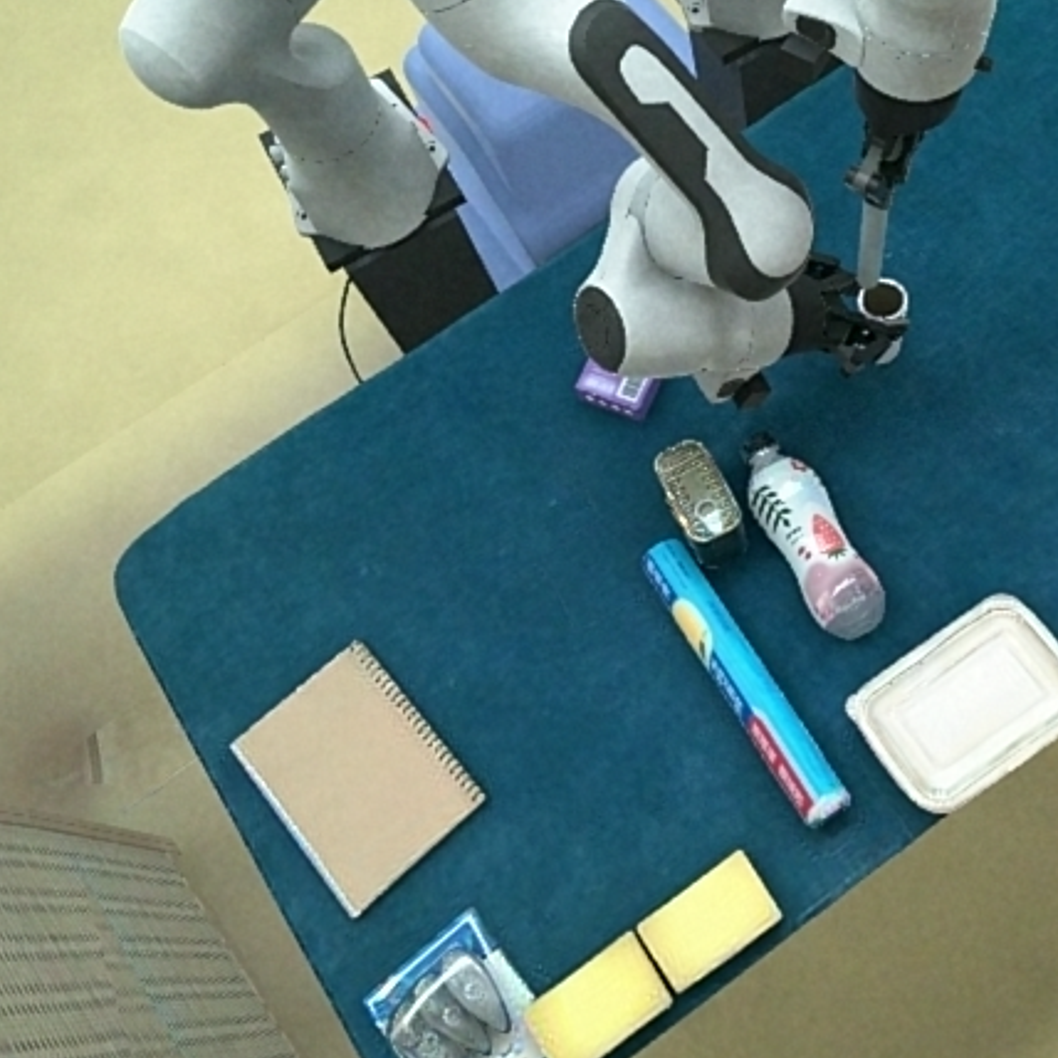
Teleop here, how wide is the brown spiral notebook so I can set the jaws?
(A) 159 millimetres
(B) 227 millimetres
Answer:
A
